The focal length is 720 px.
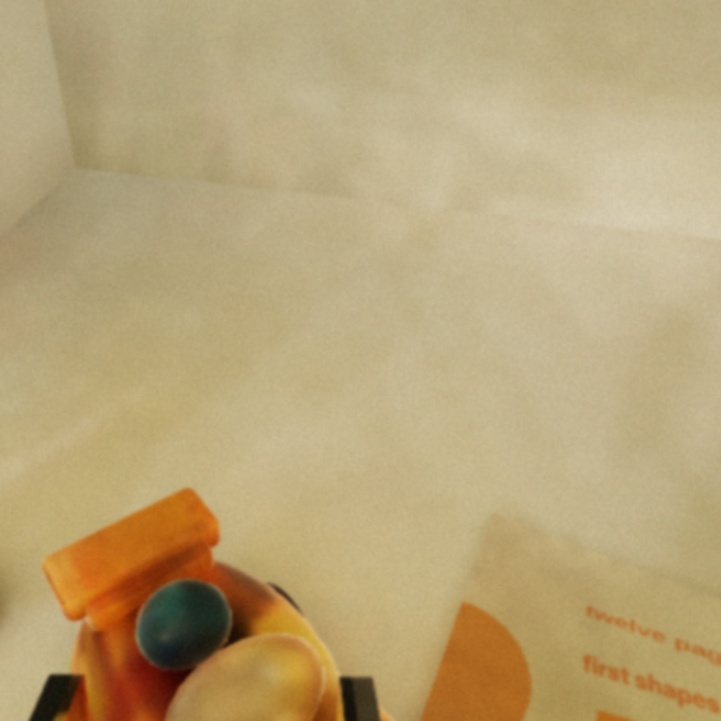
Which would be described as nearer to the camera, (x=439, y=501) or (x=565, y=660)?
(x=565, y=660)

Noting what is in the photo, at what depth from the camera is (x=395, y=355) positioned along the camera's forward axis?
1.150 feet

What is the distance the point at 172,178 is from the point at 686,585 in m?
0.39

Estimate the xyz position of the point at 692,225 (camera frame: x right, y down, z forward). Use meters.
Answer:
(0.197, -0.081, 0.461)

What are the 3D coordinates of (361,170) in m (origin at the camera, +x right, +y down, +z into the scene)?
(-0.001, -0.122, 0.468)

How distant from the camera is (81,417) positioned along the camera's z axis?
30.0 centimetres

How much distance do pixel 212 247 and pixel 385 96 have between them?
138 millimetres

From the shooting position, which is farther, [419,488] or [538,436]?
[538,436]

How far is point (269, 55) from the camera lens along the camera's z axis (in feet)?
1.42

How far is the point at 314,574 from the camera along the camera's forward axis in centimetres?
24.9

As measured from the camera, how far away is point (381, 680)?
8.72 inches

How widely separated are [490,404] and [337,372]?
0.07 m

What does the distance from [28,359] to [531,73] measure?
12.30 inches

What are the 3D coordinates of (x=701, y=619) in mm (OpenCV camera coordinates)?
(111, 85, 248)

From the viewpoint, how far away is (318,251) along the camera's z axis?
1.390 ft

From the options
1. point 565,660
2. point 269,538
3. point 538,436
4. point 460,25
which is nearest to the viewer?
point 565,660

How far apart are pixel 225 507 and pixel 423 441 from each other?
8.9 cm

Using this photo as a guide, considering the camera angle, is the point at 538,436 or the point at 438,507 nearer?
the point at 438,507

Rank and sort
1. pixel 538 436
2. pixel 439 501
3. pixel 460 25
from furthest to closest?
pixel 460 25 → pixel 538 436 → pixel 439 501

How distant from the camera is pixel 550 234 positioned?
0.46 metres

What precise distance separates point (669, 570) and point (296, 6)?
0.35 meters

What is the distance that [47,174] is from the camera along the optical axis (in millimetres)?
460

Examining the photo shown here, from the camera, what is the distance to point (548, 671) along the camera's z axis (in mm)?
227
